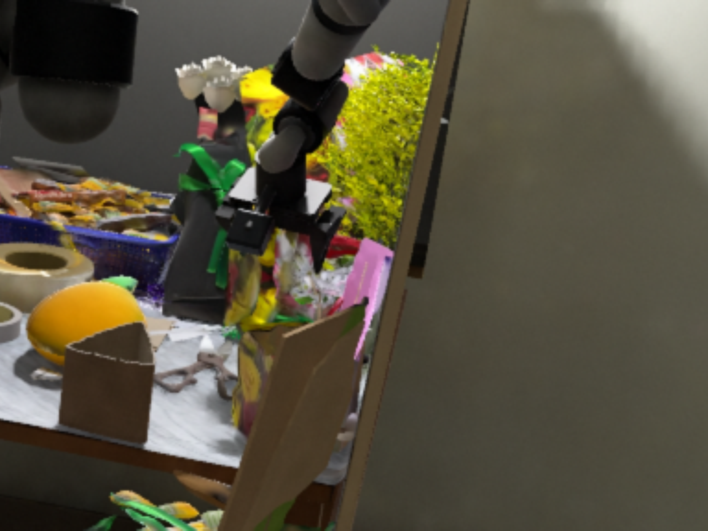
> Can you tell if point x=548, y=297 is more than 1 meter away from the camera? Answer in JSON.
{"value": true}
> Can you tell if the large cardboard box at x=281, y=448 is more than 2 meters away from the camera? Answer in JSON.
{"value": false}
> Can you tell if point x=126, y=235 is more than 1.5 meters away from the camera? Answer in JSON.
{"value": true}
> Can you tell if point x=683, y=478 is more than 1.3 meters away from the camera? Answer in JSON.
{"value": true}
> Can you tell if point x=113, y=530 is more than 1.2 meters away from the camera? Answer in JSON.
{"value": true}
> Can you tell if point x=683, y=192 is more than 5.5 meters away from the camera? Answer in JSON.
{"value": false}
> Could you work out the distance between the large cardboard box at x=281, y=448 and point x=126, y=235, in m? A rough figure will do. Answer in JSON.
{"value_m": 0.8}
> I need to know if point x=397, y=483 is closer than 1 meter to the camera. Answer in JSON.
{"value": false}
